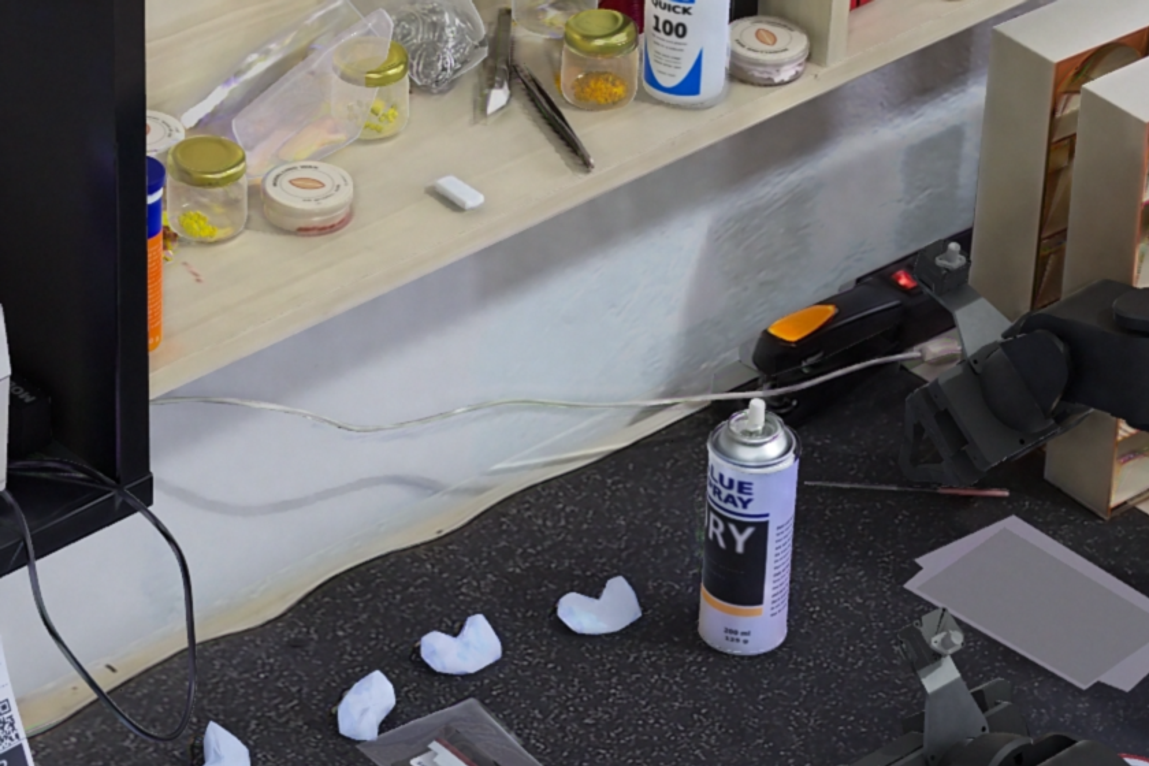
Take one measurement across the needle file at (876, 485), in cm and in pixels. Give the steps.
Physical size ≈ 13.0 cm
Endpoints: (804, 482), (1009, 493)
Apparent size = sqrt((1009 - 804)^2 + (493 - 482)^2) = 205 px
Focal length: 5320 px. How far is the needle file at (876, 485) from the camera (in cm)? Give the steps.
Distance from the camera = focal length * physical size / apparent size = 5320 * 13.0 / 205 = 337.4 cm
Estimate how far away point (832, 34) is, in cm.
315.6
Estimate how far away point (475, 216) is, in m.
3.007
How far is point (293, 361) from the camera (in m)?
3.235
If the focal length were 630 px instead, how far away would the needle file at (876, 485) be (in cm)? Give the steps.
Distance from the camera = focal length * physical size / apparent size = 630 * 13.0 / 205 = 40.0 cm
